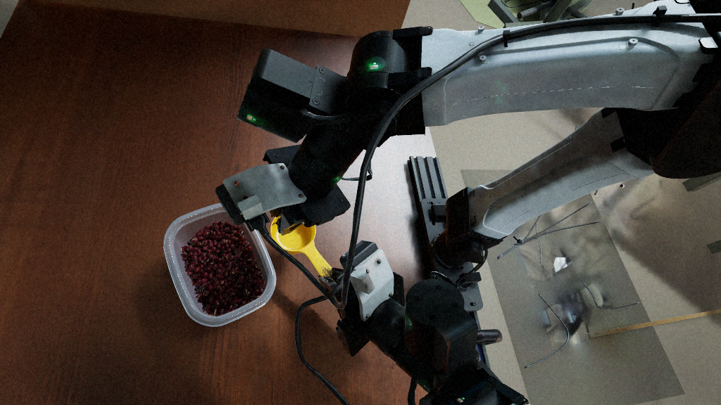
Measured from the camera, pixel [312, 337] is 0.524 m away.
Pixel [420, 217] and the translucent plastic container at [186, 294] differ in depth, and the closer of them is the translucent plastic container at [186, 294].
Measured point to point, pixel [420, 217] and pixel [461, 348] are 0.348 m apart.
